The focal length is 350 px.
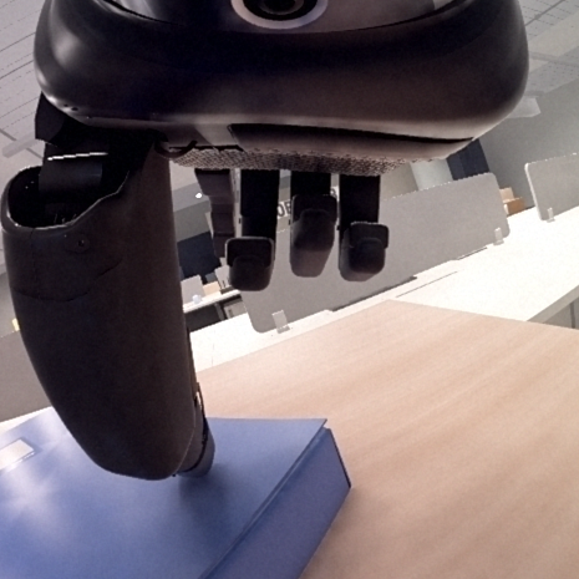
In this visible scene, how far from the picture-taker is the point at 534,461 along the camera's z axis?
10.3cm

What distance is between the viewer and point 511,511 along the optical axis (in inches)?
3.43

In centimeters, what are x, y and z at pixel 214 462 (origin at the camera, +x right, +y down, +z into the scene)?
(-3.0, 6.8, 12.3)

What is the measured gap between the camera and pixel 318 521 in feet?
0.36

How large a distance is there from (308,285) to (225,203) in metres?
0.95

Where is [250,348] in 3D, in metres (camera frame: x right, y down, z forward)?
(-0.118, 0.179, 1.046)

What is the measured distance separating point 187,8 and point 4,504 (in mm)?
208

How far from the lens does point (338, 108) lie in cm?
3.6

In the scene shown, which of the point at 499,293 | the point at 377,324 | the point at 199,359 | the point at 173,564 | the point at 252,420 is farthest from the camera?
the point at 199,359

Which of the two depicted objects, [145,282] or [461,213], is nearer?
[145,282]

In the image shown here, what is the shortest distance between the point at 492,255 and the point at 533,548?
128.3cm

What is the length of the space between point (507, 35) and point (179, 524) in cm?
13.7

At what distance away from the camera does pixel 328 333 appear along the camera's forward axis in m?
0.41

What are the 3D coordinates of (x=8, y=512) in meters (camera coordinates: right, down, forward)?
(-0.134, 0.106, 0.101)

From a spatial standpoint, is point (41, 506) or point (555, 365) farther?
point (555, 365)

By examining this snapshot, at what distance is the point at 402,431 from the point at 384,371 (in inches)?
3.33

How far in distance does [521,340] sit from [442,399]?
8.3 cm

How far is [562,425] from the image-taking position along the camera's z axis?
0.11m

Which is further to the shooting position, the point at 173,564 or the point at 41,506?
the point at 41,506

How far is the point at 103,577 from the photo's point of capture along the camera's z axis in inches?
2.58

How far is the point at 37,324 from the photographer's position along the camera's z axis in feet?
0.15

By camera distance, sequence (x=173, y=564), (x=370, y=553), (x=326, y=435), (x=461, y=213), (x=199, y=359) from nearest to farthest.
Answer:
(x=173, y=564)
(x=370, y=553)
(x=326, y=435)
(x=199, y=359)
(x=461, y=213)

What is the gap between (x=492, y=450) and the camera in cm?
12.3
